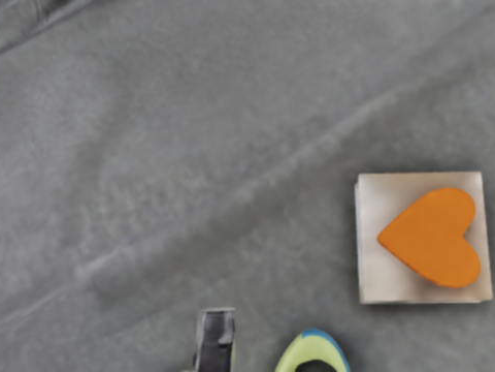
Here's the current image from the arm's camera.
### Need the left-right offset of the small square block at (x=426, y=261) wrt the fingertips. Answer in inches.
right: 1.5 in

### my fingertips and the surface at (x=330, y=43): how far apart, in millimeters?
about 162 mm

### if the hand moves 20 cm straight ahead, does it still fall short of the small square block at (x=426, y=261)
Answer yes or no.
no

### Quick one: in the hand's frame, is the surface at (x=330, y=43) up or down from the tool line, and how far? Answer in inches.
up: 3.0 in

